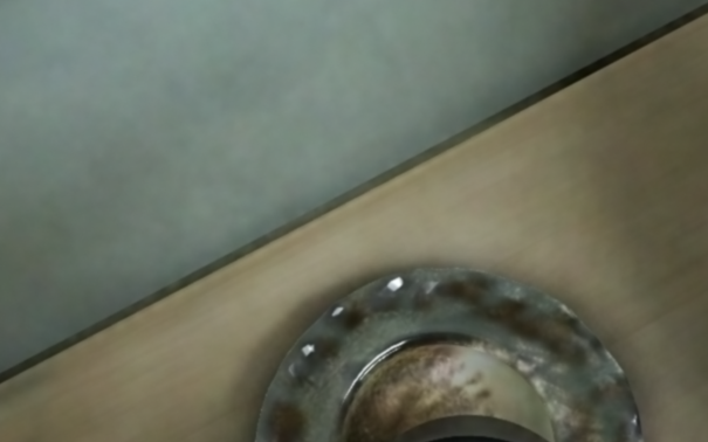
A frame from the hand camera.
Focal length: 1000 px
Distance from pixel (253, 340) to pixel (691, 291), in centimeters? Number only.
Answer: 11.2
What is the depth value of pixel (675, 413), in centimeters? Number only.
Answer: 23.0
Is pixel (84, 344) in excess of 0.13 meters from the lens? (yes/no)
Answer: yes
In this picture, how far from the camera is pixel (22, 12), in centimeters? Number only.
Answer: 18.2
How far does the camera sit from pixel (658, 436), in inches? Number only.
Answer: 9.0
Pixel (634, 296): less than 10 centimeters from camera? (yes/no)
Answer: no
